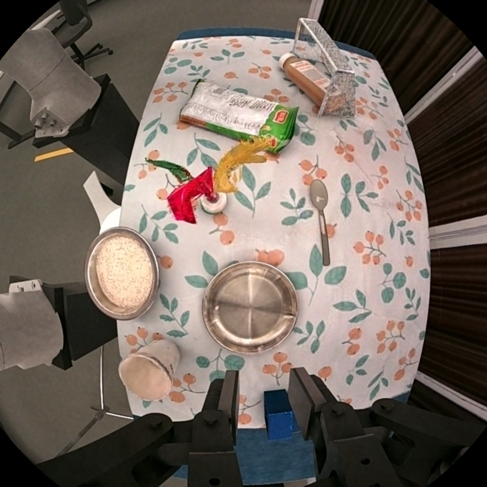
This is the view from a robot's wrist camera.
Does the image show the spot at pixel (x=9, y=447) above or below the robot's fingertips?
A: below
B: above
A
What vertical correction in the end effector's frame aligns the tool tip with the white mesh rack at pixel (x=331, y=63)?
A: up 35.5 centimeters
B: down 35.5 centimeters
A
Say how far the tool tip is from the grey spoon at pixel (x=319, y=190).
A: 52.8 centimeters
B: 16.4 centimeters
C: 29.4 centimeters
C
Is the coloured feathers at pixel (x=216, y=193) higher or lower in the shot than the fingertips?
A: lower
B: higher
B
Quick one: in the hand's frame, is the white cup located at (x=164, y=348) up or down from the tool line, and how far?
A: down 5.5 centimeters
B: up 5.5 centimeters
A
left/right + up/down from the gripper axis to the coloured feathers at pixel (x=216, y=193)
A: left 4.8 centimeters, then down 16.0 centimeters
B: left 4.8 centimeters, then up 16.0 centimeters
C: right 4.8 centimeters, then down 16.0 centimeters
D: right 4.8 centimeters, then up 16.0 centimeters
B
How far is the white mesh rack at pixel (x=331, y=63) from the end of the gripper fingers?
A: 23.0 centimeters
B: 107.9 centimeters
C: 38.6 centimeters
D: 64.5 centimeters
C
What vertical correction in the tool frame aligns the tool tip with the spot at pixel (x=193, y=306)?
Up 0.1 centimeters
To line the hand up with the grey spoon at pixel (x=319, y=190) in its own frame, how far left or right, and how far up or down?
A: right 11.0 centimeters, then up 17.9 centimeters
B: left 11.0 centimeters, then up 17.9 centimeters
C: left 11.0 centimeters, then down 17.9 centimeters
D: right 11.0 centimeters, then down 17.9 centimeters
A
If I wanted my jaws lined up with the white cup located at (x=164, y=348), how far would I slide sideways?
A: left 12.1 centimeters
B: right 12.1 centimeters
A
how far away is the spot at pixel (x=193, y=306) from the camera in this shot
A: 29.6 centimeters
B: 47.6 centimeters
A
